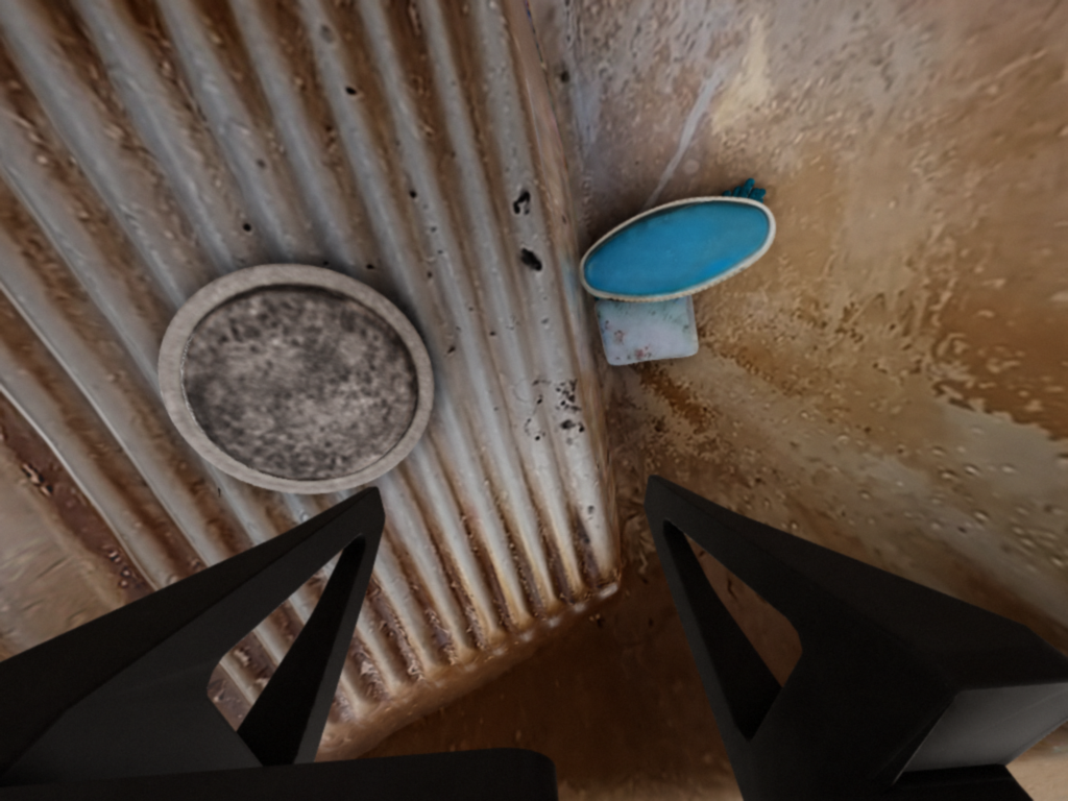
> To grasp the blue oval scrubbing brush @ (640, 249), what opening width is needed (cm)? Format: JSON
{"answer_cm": 6.4}
